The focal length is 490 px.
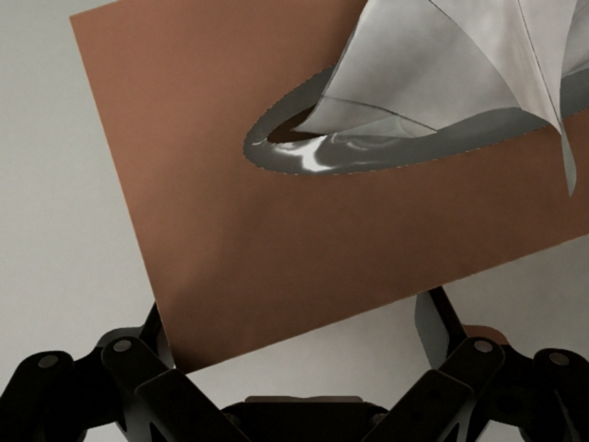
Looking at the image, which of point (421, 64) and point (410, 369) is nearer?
point (421, 64)

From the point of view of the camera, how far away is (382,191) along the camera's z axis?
14.6 cm

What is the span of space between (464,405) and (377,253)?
4.7cm

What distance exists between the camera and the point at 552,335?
259 millimetres

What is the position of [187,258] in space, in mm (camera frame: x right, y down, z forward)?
(-32, 11, 144)

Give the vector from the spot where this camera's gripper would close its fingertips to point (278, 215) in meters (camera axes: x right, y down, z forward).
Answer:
(-0.007, -0.025, -0.051)

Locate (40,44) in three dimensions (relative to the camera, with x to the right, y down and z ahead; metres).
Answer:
(-0.145, -0.101, 0.278)

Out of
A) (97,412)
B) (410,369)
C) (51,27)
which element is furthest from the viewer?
(51,27)

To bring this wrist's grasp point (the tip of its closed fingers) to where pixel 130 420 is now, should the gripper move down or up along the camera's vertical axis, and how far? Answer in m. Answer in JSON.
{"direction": "down", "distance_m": 0.029}

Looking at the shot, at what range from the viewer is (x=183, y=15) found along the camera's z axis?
0.15 metres

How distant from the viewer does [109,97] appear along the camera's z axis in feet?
0.49

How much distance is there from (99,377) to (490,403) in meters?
0.11

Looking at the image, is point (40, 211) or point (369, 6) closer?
point (369, 6)

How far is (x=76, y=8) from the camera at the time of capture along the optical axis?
0.919ft

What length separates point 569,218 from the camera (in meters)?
0.14

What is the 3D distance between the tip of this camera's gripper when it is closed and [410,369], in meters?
0.10

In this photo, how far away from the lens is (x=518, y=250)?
143 mm

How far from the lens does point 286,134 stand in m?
0.18

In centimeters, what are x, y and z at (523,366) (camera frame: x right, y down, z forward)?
(6.4, 4.1, 13.6)

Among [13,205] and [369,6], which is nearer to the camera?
[369,6]

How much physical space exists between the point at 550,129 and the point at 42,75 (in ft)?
0.86

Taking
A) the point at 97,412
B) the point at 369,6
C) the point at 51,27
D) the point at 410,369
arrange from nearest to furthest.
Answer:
1. the point at 369,6
2. the point at 97,412
3. the point at 410,369
4. the point at 51,27

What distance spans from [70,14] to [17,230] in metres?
0.13

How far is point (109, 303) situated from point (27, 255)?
5.3cm

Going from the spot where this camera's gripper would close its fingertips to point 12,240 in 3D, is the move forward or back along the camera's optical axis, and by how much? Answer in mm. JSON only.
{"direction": "forward", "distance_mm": 70}

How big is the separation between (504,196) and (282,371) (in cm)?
15.8

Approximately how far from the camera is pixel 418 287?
0.14 meters
